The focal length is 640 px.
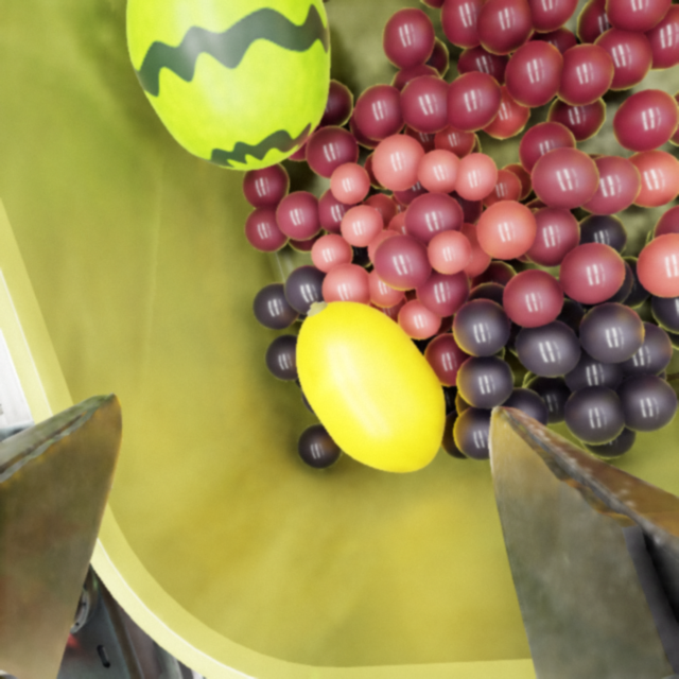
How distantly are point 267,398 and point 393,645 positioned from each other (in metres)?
0.138

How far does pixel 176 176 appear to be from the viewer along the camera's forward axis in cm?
27.9

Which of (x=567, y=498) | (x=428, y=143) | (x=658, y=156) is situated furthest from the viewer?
(x=428, y=143)

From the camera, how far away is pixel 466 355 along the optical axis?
0.867 ft

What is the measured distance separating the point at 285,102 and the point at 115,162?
7.5cm

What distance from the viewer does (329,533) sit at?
26.1 centimetres

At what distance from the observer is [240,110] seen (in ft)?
0.695

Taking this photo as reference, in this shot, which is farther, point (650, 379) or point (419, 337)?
point (419, 337)

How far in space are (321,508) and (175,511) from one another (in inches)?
2.76

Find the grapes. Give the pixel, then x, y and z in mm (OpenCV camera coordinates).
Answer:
(582, 311), at (98, -11, 258)

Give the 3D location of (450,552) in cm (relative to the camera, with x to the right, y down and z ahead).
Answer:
(4.0, 7.6, 23.0)

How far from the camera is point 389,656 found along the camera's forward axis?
0.190 m

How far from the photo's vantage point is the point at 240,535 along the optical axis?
0.243 meters

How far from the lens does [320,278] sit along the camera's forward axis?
0.905ft

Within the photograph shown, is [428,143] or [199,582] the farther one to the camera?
[428,143]

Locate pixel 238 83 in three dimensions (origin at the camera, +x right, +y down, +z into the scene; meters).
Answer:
(-0.033, -0.083, 0.207)

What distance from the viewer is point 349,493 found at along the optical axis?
290 millimetres

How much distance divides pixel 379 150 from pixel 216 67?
7.5 cm

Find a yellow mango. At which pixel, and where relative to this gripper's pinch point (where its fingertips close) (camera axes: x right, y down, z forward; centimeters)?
(383, 375), offset (2.4, 0.0, 9.7)
